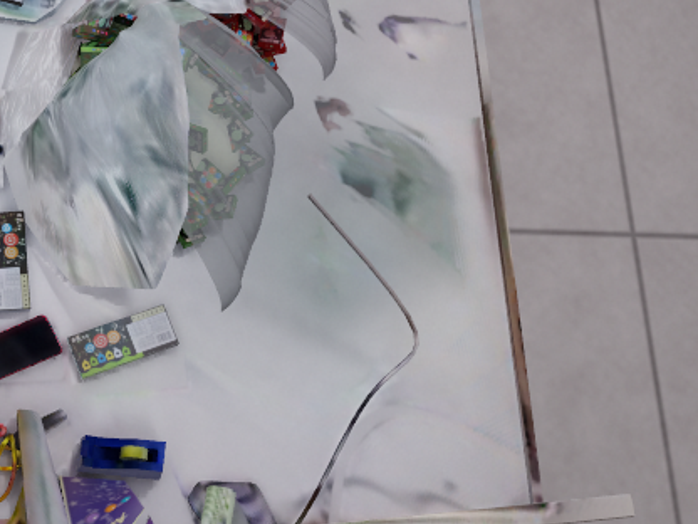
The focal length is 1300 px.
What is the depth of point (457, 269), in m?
2.60
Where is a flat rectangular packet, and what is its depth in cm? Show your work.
Position in the image: (91, 346)
Edge pixels: (73, 358), (170, 324)
Size in the image = √((170 - 73)² + (358 - 324)²) = 103 px
True size ≈ 19.0 cm
Distance from the camera = focal length · true size / size in the image = 1300 · 19.0 / 103 = 239.8 cm
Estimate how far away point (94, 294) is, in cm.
241.6
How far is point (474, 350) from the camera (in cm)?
255.0
